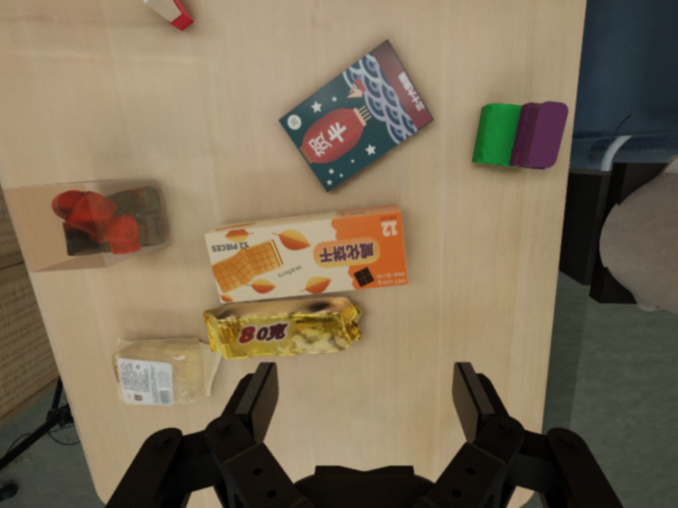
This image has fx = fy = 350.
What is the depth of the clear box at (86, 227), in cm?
33.8
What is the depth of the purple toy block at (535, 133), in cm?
35.8
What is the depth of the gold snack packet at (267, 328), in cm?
46.0
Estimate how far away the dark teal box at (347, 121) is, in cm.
38.7
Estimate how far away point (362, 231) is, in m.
0.389
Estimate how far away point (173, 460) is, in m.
0.113
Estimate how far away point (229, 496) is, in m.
0.110
